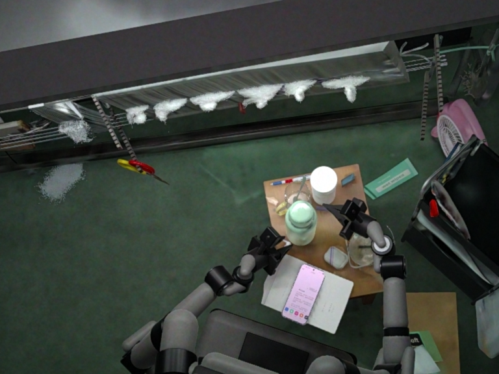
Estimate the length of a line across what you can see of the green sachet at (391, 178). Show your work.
Physical size ~ 18.1 cm
Edges: (368, 194), (413, 165)
Size in pixels = sqrt((413 - 368)**2 + (194 - 165)**2) = 54 px
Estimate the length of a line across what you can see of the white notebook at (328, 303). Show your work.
Physical size ~ 14.9 cm
Edges: (320, 328), (338, 276)
Size in pixels = sqrt((338 - 320)**2 + (328 - 276)**2) = 55 px
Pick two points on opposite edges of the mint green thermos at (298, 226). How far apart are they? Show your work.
Physical size ~ 7.9 cm
Edges: (285, 226), (316, 226)
Size in pixels = 316 - 285 = 31 px
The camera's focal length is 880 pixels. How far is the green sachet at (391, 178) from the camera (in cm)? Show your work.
Distance = focal length * physical size / size in pixels = 880 * 18.1 / 54 = 295.0 cm
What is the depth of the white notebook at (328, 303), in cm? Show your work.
Distance = focal length * physical size / size in pixels = 880 * 14.9 / 55 = 238.4 cm
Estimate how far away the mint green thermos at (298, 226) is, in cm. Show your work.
Distance = focal length * physical size / size in pixels = 880 * 7.9 / 31 = 224.3 cm
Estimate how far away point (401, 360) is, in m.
2.14
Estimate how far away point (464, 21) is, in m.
1.64
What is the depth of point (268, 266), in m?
2.37
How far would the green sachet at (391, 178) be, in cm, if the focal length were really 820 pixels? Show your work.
Distance = focal length * physical size / size in pixels = 820 * 18.1 / 54 = 274.9 cm
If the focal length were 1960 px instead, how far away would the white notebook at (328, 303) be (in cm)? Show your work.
Distance = focal length * physical size / size in pixels = 1960 * 14.9 / 55 = 531.0 cm
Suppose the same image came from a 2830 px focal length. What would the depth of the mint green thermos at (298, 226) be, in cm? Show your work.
Distance = focal length * physical size / size in pixels = 2830 * 7.9 / 31 = 721.2 cm
